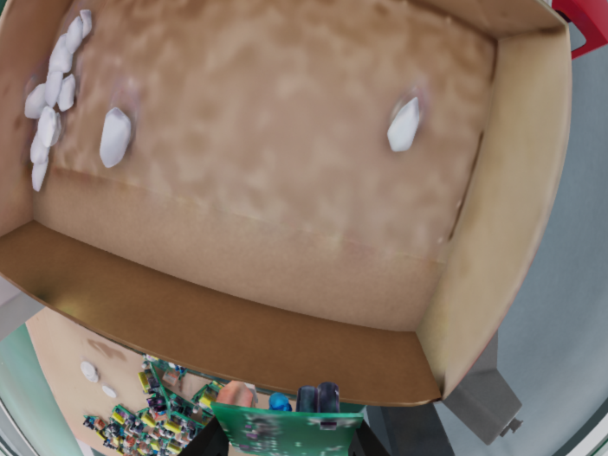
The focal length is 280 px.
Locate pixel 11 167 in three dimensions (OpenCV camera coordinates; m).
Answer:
(-0.249, -0.054, 0.135)

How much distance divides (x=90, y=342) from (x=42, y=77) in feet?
0.855

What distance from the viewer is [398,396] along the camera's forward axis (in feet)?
0.459

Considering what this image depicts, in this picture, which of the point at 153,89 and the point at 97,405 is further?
the point at 97,405

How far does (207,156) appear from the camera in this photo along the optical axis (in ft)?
0.538

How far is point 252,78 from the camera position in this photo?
0.151 meters

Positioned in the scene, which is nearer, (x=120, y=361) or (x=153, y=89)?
(x=153, y=89)

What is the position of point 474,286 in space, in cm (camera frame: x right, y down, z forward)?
(10.6, 3.6, 14.6)

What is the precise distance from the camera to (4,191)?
0.133m

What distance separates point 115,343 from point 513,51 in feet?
1.339

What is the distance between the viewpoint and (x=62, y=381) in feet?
0.774

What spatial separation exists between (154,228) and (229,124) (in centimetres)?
8.9

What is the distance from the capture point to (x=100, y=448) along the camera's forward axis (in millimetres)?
291

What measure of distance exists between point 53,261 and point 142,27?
18.9cm

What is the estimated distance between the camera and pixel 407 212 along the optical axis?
17.3cm

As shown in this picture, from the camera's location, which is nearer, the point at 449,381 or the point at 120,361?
the point at 449,381

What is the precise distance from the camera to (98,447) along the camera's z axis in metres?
0.291
